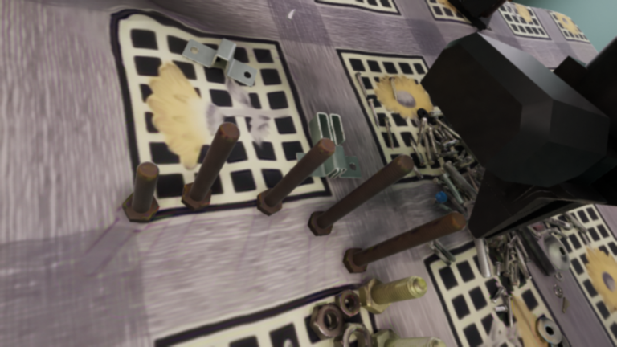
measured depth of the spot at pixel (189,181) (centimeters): 18.8
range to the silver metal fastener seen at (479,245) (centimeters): 21.3
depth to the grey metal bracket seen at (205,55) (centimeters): 22.7
